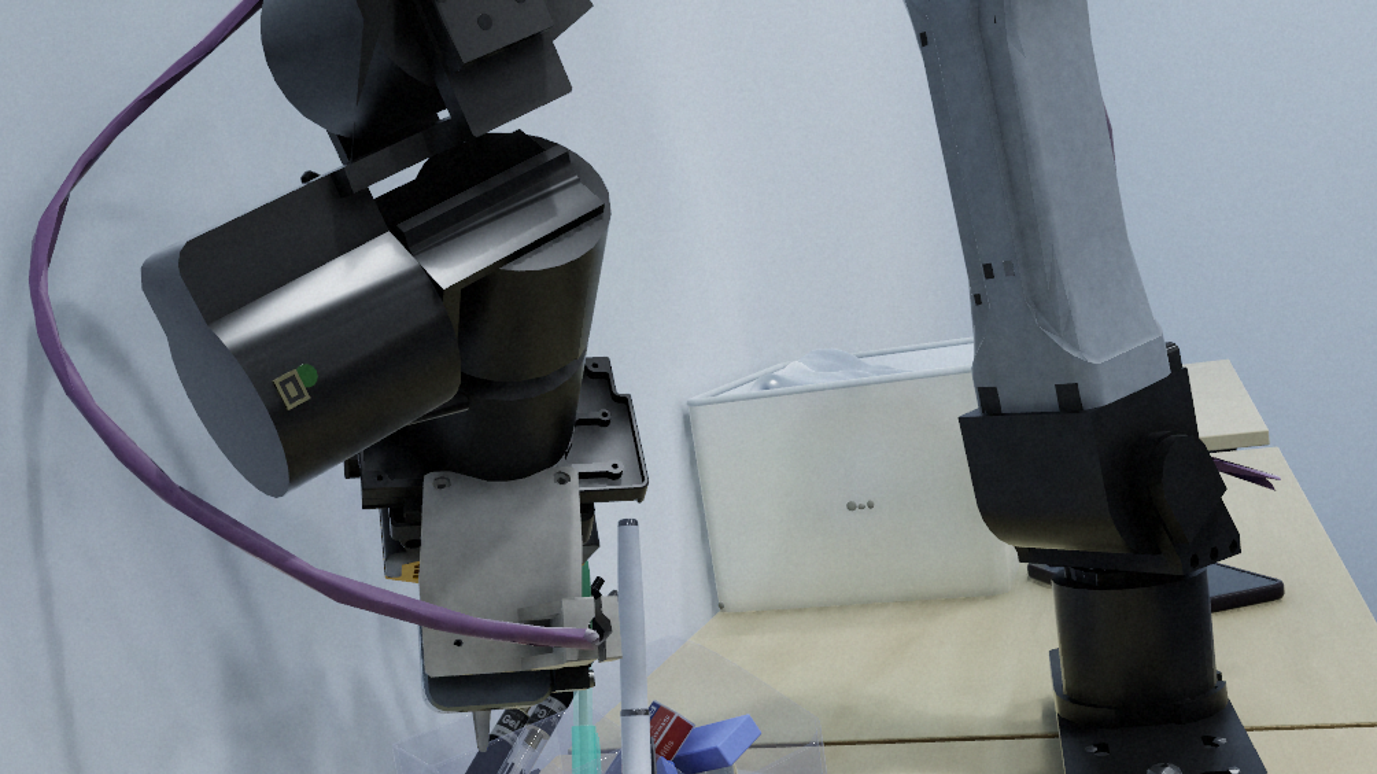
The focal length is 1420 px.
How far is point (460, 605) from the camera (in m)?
0.45
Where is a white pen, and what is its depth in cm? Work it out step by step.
Location: (634, 686)
Endpoints: (627, 518), (634, 709)
Span in the image = sqrt((634 - 627)**2 + (709 - 518)**2) = 191 px
Physical span ~ 7.9 cm
Depth = focal length * physical span / span in the image = 1420 * 7.9 / 191 = 58.7 cm
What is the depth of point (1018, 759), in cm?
64.1
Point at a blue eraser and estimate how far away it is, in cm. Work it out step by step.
Location: (715, 743)
Endpoints: (674, 756), (761, 734)
Span in the image = sqrt((761 - 674)**2 + (756 - 734)**2) = 90 px
Physical span ~ 4.0 cm
Depth = focal length * physical span / span in the image = 1420 * 4.0 / 90 = 63.1 cm
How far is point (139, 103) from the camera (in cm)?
43.2
